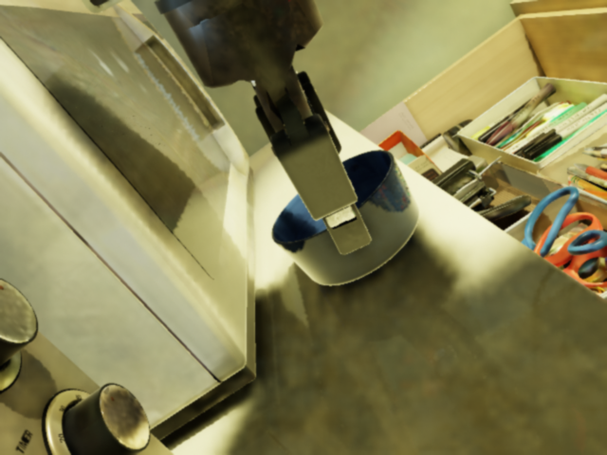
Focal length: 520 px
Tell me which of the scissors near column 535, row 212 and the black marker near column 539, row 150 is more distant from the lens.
the black marker
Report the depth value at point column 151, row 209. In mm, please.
311 mm
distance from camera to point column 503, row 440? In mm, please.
206 mm
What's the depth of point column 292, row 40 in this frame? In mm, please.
254 mm
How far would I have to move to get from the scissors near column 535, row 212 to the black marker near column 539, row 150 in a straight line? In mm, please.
146 mm
